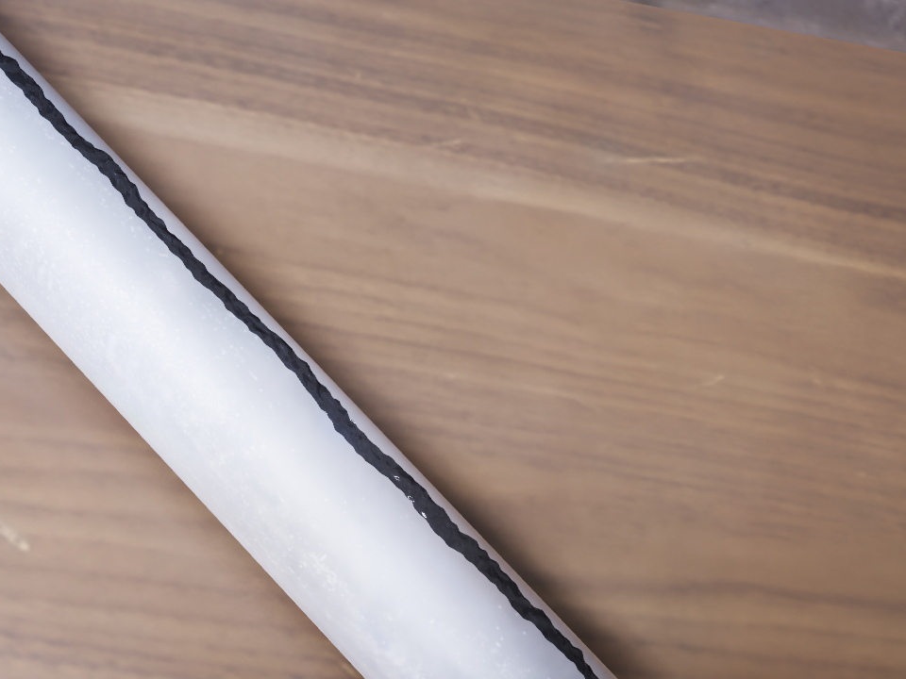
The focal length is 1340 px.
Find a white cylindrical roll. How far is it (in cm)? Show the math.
Pixel: (233, 436)
Edge pixels: (113, 406), (241, 284)
Span in the image = √((241 − 113)² + (406 − 284)²) = 177 px
Physical span ≈ 4.5 cm
Distance from the camera = focal length × physical span / span in the image = 1340 × 4.5 / 177 = 34.1 cm
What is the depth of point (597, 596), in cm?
36.7
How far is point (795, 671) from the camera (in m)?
0.369
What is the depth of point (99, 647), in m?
0.343
